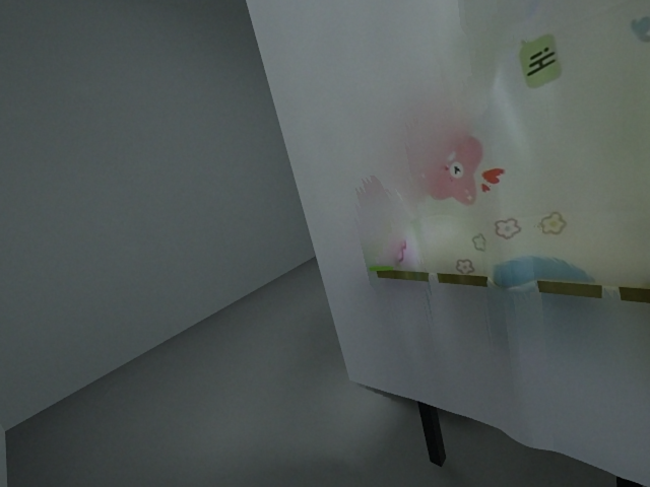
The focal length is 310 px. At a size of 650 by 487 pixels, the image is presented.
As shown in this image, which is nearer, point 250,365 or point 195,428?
point 195,428

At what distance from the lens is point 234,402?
5.311ft

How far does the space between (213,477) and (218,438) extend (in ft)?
0.62

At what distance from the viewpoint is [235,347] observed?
2.16 metres

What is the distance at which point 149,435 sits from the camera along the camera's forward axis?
5.047ft

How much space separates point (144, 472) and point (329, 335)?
1109 millimetres

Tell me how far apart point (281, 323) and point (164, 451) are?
3.474 feet

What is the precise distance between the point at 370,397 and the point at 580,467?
0.74 meters

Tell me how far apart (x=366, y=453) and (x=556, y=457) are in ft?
2.00

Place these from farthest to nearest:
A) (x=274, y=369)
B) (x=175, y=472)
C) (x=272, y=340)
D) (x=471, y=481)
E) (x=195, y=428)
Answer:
1. (x=272, y=340)
2. (x=274, y=369)
3. (x=195, y=428)
4. (x=175, y=472)
5. (x=471, y=481)

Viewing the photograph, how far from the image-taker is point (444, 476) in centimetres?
101.7

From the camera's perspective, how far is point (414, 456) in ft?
3.63

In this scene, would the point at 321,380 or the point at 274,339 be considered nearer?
the point at 321,380

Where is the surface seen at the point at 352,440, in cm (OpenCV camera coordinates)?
(10.9, 77.3, 122.7)

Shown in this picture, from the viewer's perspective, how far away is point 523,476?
96.0 centimetres

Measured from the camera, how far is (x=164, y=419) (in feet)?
5.34

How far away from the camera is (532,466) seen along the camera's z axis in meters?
0.98

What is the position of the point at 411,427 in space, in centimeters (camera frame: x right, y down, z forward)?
(33.7, 71.5, 121.8)

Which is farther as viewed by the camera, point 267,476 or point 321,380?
point 321,380

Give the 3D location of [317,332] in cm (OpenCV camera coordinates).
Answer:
(-5.0, 58.8, 207.7)

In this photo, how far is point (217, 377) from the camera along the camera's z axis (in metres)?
1.86

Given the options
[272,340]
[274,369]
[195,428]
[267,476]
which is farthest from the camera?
[272,340]

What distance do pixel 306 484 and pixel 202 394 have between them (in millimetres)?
891
